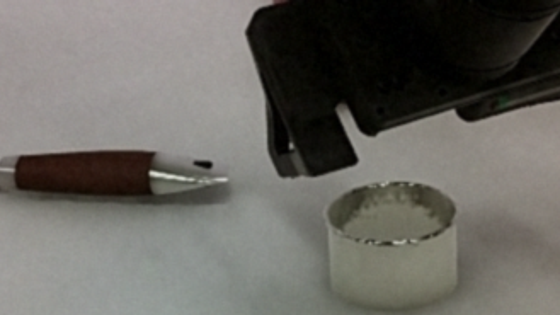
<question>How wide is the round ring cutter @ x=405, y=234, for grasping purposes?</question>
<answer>2.2 inches.</answer>
